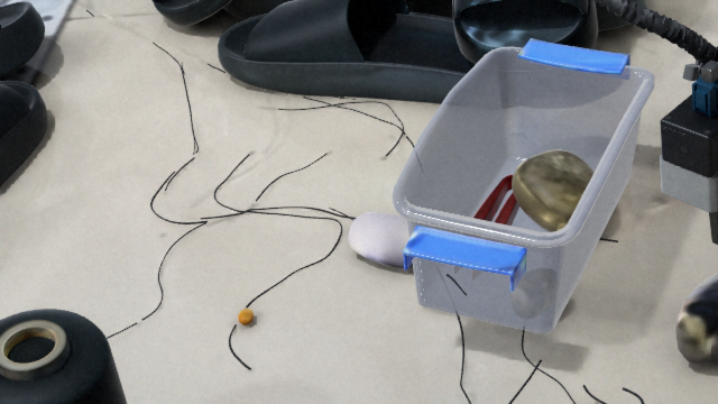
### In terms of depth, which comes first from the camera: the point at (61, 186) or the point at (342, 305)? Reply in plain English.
It's the point at (342, 305).

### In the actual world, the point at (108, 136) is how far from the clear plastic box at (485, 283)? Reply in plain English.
About 36.4 centimetres apart.

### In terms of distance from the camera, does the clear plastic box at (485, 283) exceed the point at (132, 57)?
no

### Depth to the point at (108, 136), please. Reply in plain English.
It's about 102.0 centimetres away.

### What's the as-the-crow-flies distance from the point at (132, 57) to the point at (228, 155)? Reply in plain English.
It comes to 18.5 centimetres.

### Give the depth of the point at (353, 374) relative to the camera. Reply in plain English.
About 77.9 centimetres.

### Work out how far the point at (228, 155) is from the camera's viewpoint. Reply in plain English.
Estimated at 98.2 centimetres.

